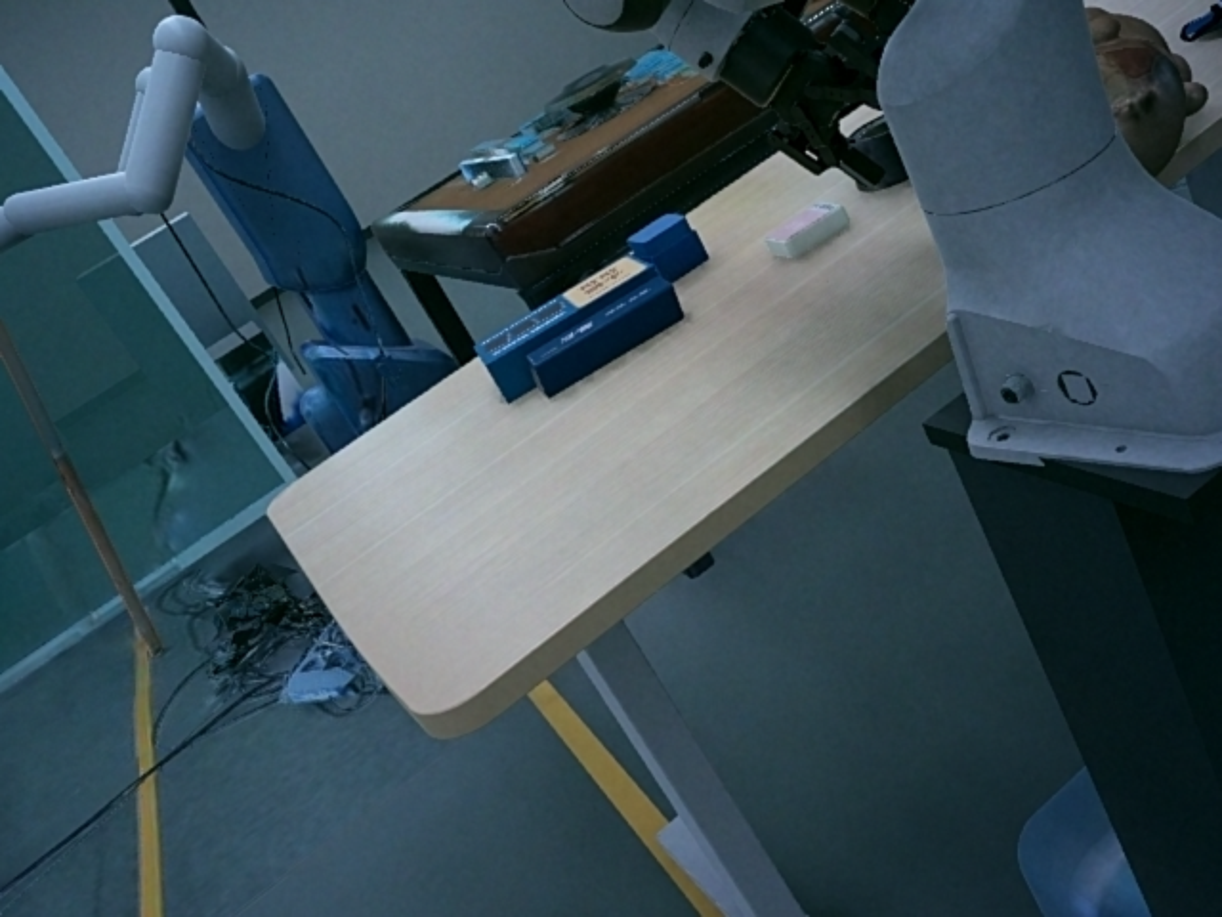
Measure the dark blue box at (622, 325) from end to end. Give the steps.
Real size ~ 16.7 cm
Endpoints: (534, 378), (675, 294)
Size in the image = sqrt((675 - 534)**2 + (378 - 294)**2) = 164 px
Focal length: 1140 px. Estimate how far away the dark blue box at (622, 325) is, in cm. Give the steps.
Depth = focal length * real size / size in the image = 1140 * 16.7 / 164 = 116.1 cm
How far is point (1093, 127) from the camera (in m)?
0.591
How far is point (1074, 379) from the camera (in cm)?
61.5
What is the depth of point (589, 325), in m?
1.173
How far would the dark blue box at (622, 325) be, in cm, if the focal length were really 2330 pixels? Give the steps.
Depth = focal length * real size / size in the image = 2330 * 16.7 / 164 = 237.3 cm
